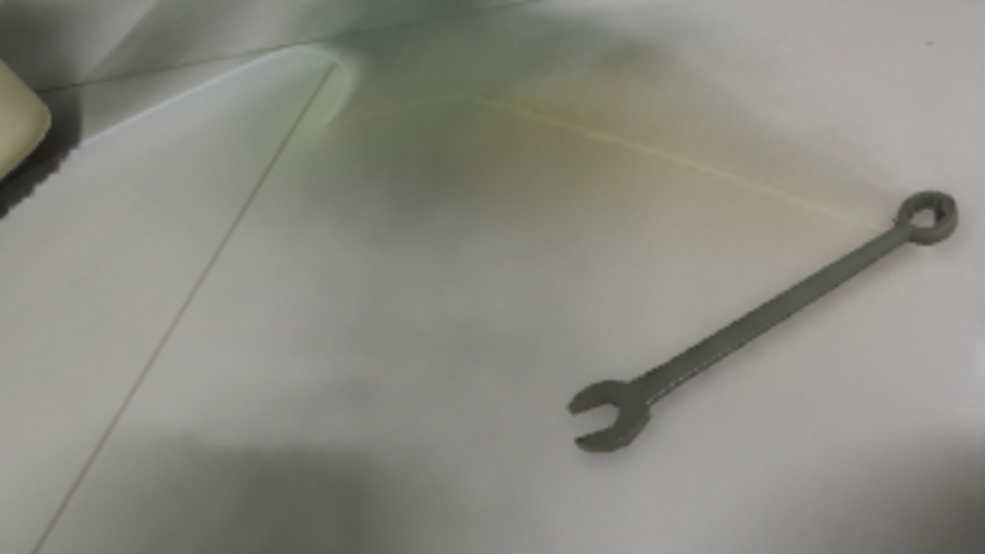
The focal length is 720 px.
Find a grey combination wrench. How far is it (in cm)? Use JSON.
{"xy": [669, 372], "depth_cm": 27.2}
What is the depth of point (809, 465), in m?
0.24
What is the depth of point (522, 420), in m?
0.29
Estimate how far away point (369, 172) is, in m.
0.42
